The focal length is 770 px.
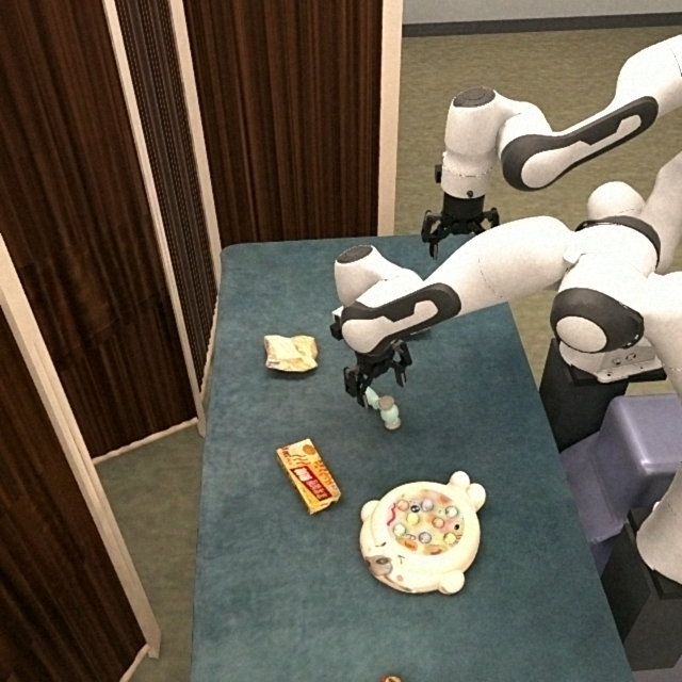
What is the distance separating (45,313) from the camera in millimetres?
1925

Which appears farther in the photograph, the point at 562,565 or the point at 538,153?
the point at 562,565

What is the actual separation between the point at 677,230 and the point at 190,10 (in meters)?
1.50

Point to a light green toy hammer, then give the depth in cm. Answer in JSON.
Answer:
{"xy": [390, 422], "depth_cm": 159.9}

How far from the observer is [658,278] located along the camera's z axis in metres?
1.03

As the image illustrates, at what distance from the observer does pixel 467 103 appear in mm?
1276

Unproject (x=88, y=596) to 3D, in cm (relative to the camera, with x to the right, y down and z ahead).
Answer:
(-52.9, 53.5, 161.7)

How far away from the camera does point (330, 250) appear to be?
2.05m

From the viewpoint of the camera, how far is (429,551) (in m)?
1.35

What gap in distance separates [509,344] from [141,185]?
3.102ft

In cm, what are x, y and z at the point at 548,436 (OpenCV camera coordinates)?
(42.9, 19.7, 159.4)

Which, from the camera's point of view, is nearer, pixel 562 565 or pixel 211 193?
pixel 562 565

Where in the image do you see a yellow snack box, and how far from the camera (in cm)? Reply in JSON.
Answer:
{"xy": [312, 493], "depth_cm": 147.2}

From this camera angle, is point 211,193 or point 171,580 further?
point 211,193

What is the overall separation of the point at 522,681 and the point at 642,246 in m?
0.71

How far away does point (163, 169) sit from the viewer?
2.06m

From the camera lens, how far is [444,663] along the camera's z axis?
126.4 cm

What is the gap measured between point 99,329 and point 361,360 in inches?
34.84

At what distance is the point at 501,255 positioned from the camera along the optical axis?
1.08 meters
